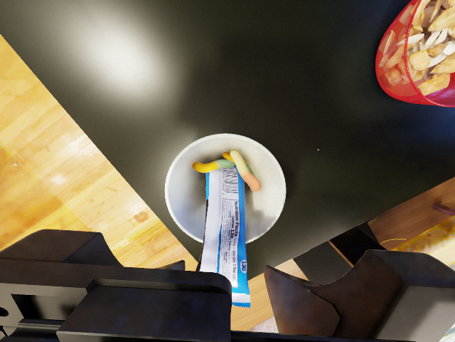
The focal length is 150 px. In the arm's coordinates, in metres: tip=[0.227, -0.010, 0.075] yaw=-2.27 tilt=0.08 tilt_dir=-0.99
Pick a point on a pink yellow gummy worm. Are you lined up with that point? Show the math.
Pink yellow gummy worm: at (251, 178)
Spot straight below the gripper: (225, 255)
Gap right in the image ≈ 0.025 m
Gap up in the image ≈ 0.070 m
Image right, in the arm's axes = (cos(yaw), sin(yaw)) = (cos(-2.27), sin(-2.27)) = (-0.644, -0.765)
Image up, in the arm's axes = (-sin(yaw), cos(yaw)) = (0.765, -0.644)
Move = gap right × image right + gap up × image up = 0.025 × (-0.644, -0.765) + 0.070 × (0.765, -0.644) = (0.037, -0.064) m
Target = tip + move = (0.227, -0.010) + (0.037, -0.064) = (0.264, -0.074) m
Length of the move = √(0.037² + (-0.064)²) = 0.074 m
Lined up (within 0.02 m)? 0.074 ≥ 0.02, so no
